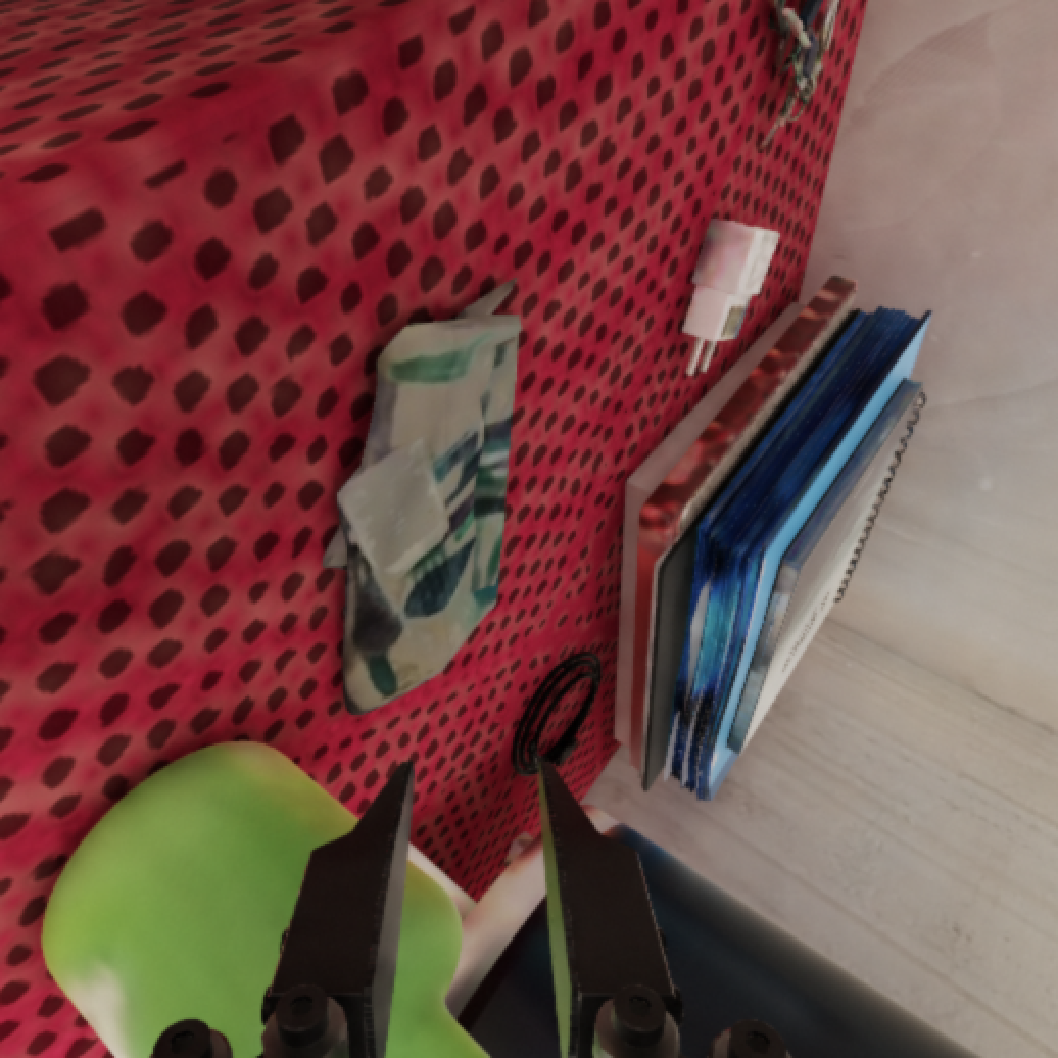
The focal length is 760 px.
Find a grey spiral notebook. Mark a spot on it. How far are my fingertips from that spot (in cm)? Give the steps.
Where the fingertips would meet: pixel (476, 773), depth ≈ 15.6 cm
Grey spiral notebook: pixel (820, 527), depth ≈ 40.2 cm
Ahead = object depth - fingertip depth = 40.2 - 15.6 = 24.6 cm
Right of the fingertips ≈ 18.0 cm
Down from the fingertips ≈ -5.8 cm
Total distance = √(ahead² + right² + down²) = √(24.6² + 18.0² + (-5.8)²) = 31.0 cm
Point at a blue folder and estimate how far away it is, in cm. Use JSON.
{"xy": [901, 370], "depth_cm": 45.4}
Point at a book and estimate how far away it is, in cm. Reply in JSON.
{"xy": [736, 397], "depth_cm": 41.3}
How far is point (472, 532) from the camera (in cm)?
27.9
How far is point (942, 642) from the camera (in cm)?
70.9
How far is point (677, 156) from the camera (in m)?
0.293
